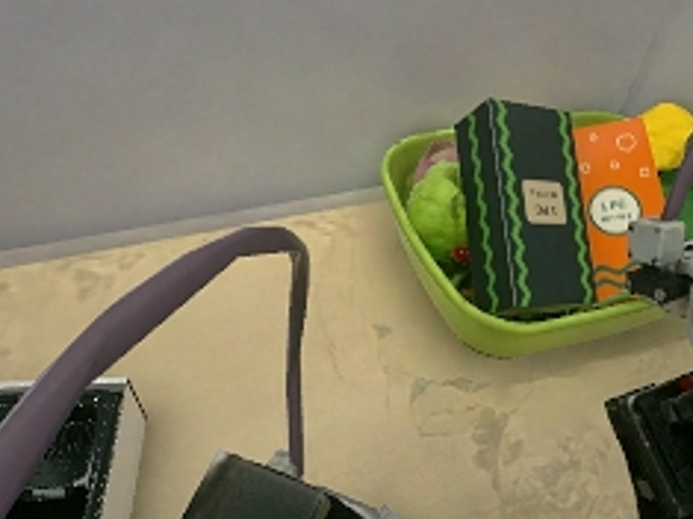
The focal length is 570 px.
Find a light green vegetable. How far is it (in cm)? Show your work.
Pixel: (426, 216)
Edges: (407, 215), (465, 206)
Apparent size = sqrt((465 - 407)^2 + (215 - 206)^2) = 59 px
Physical size: about 5.3 cm
Depth = focal length * physical size / apparent size = 570 * 5.3 / 59 = 51.2 cm
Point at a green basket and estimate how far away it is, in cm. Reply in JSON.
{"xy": [396, 178], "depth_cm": 61.9}
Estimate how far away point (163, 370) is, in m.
0.50
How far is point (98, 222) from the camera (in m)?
0.57
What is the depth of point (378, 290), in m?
0.58
